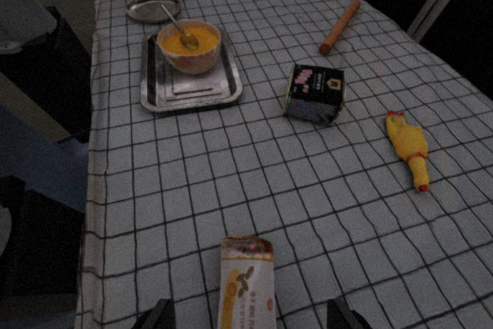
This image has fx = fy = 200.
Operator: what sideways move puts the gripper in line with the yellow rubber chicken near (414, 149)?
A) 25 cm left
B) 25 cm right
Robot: B
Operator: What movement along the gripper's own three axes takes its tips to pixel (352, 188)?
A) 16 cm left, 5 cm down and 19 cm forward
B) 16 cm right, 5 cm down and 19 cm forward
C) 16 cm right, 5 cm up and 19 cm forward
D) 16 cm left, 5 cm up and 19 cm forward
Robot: C
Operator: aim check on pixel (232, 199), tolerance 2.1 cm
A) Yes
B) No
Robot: B
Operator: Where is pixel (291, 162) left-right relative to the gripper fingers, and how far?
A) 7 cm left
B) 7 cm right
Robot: B
